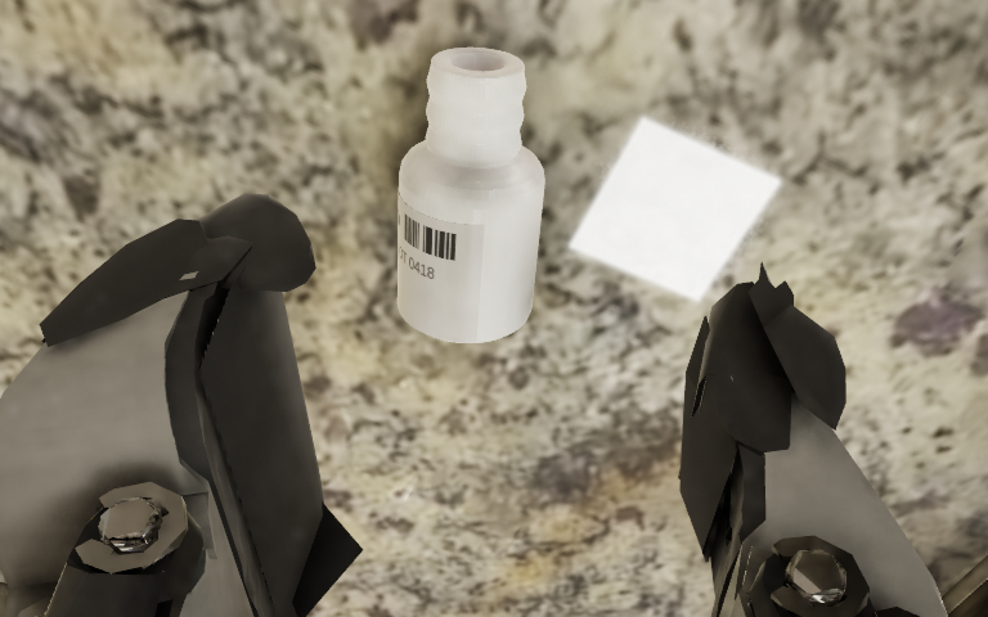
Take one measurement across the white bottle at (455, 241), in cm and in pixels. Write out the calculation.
Real size ≈ 3.1 cm
Edge pixels: (397, 239), (537, 246)
Apparent size = √((537 − 397)² + (246 − 239)²) = 140 px
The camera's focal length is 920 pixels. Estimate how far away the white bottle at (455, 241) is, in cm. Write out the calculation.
Distance from the camera = focal length × real size ÷ apparent size = 920 × 3.1 ÷ 140 = 20.4 cm
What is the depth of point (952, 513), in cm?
27.8
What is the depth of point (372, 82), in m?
0.210
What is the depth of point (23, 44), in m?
0.207
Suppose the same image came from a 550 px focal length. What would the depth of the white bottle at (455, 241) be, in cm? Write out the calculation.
Distance from the camera = focal length × real size ÷ apparent size = 550 × 3.1 ÷ 140 = 12.2 cm
